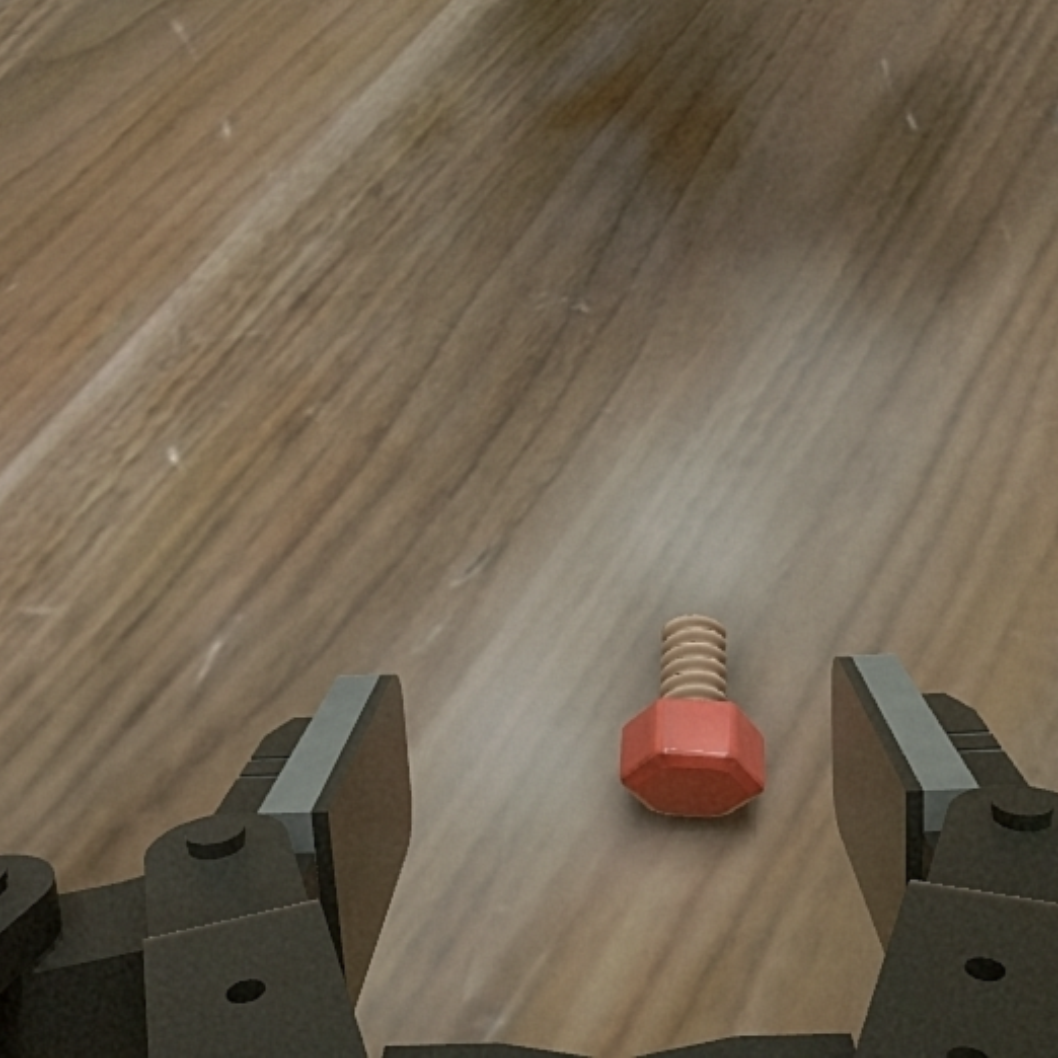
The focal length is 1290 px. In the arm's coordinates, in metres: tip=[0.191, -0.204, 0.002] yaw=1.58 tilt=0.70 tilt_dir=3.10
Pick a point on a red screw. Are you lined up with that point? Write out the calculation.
Red screw: at (698, 738)
Going straight down, the gripper lands at: (612, 881)
Offset right in the image ~ 0.015 m
Offset up in the image ~ 0.019 m
Image right, in the arm's axes = (cos(yaw), sin(yaw)) = (cos(1.58), sin(1.58)) = (-0.009, 1.000)
Image up, in the arm's axes = (-sin(yaw), cos(yaw)) = (-1.000, -0.009)
Move = offset right * image right + offset up * image up = 0.015 * (-0.009, 1.000) + 0.019 * (-1.000, -0.009) = (-0.019, 0.015) m
New position = tip + move = (0.191, -0.204) + (-0.019, 0.015) = (0.172, -0.189) m
Distance to move = sqrt((-0.019)**2 + 0.015**2) = 0.024 m
Lined up (within 0.02 m)? 0.024 >= 0.02, so no
